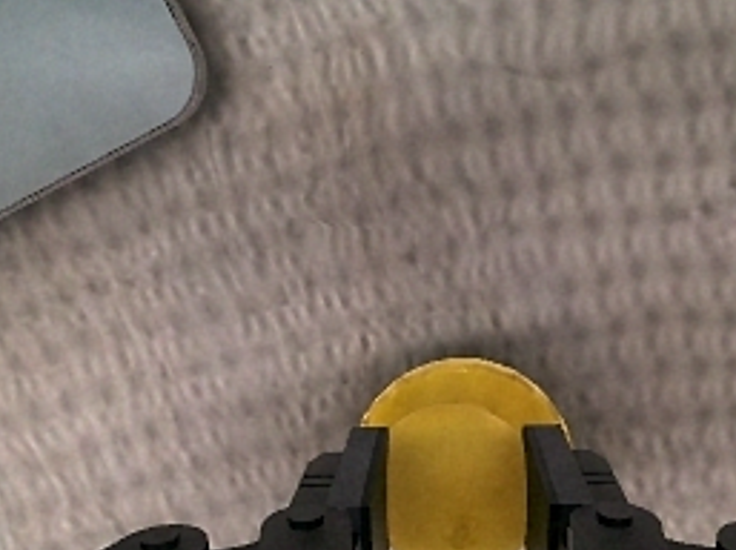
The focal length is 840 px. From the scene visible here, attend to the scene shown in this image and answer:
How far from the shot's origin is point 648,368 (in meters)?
0.184

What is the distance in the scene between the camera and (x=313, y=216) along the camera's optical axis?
0.185 meters

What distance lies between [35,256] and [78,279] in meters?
0.010

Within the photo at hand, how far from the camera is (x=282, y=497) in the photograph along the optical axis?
0.649ft

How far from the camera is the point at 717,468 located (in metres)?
0.187

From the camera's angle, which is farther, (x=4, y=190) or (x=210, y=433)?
(x=210, y=433)

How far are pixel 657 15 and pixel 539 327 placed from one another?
68 millimetres

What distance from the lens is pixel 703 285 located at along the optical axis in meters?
0.180

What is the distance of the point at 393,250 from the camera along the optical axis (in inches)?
7.29

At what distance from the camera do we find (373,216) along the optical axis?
184 millimetres

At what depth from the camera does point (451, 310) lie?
0.186 meters

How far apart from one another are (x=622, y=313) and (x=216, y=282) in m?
0.090

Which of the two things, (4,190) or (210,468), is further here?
(210,468)

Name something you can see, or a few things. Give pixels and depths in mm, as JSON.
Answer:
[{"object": "small yellow toy", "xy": [451, 499], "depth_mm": 137}]

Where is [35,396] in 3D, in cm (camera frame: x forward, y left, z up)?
(19.8, 7.7, -2.9)

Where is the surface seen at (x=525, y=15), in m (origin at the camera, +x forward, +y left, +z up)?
(0.175, -0.032, 0.051)

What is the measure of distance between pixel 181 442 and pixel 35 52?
0.087 metres
